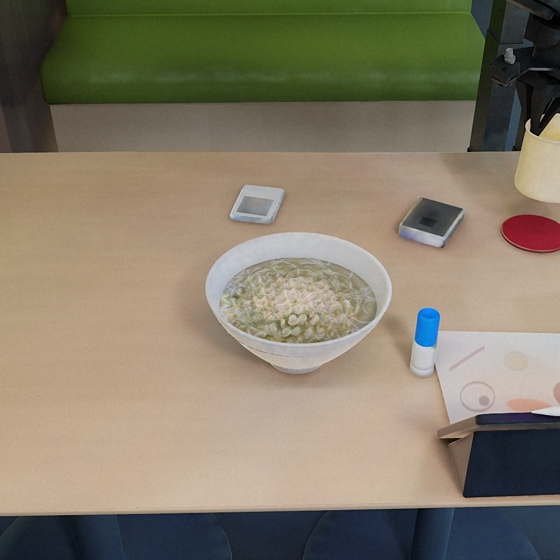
(1) Of the white bowl at pixel (281, 314) and the red round coaster at pixel (513, 231), which one is farther from the camera?
Solution: The more distant is the red round coaster.
(2) Tell me the distance between the camera and the small dark grey box at pixel (426, 224). Roughly is fine.
Solution: Roughly 116 cm.
(3) What is the depth value of the spot at (378, 25)? Roughly is fine.
Solution: Somewhere near 265 cm.
